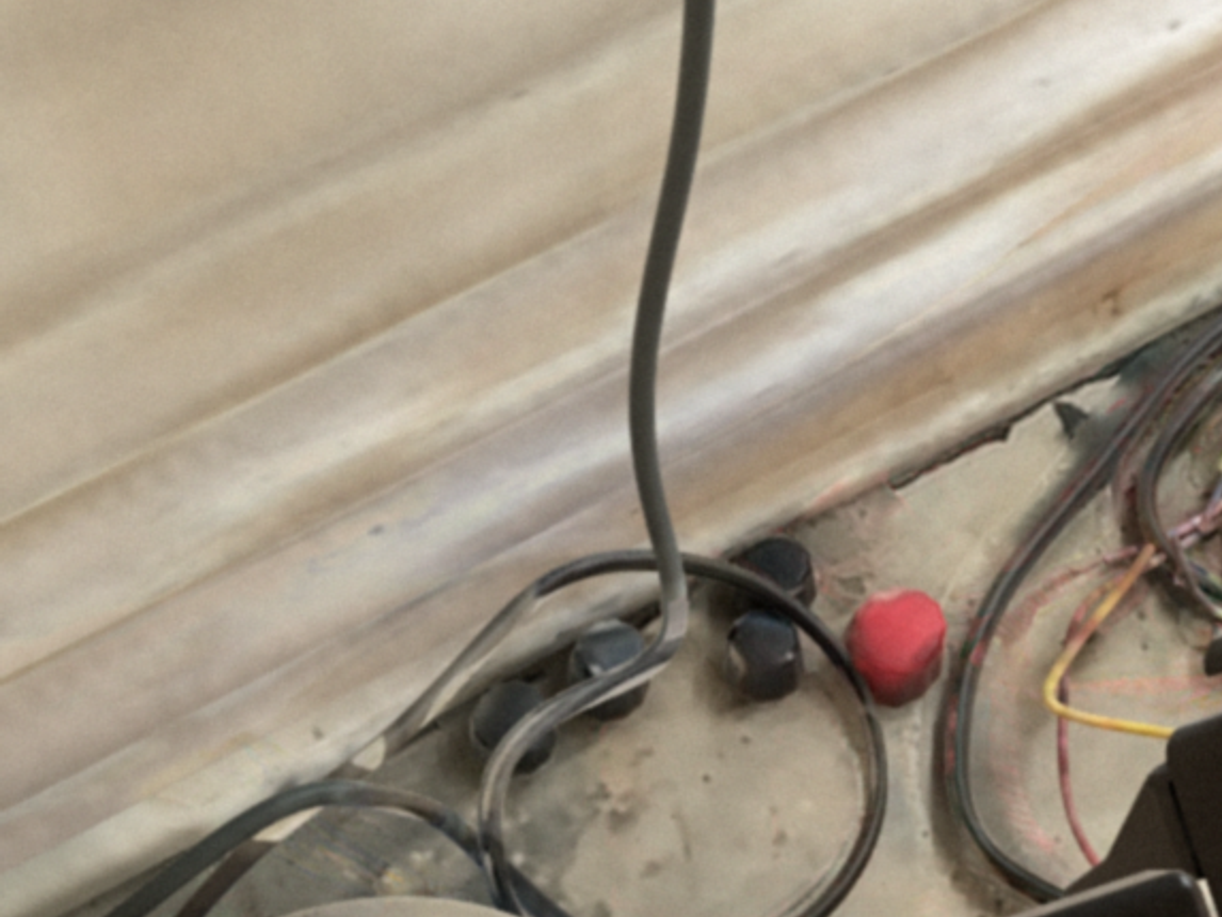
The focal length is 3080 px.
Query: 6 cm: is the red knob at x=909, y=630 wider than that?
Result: No.
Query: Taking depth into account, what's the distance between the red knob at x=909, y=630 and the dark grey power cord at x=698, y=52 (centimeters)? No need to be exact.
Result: 28 cm.
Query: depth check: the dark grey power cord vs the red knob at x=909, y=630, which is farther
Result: The red knob.
